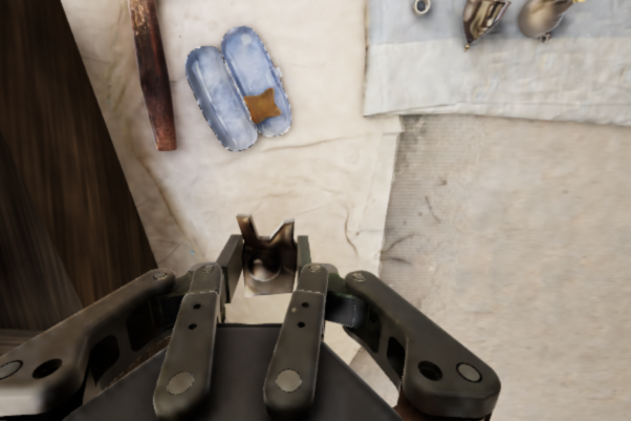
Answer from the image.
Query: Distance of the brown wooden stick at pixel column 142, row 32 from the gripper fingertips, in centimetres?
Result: approx. 38.6 cm
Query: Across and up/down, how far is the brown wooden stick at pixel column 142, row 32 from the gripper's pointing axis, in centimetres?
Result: 19.4 cm left, 18.9 cm up
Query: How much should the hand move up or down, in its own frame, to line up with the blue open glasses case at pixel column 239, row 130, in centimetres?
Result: 5.8 cm up
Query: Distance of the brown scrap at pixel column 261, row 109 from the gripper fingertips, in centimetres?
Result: approx. 30.4 cm
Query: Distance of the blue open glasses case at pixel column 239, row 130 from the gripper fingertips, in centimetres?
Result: approx. 30.4 cm
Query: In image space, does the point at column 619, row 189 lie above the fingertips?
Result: yes
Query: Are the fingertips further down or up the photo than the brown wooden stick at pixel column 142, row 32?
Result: down
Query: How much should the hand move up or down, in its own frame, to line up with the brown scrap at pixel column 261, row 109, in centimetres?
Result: 8.9 cm up
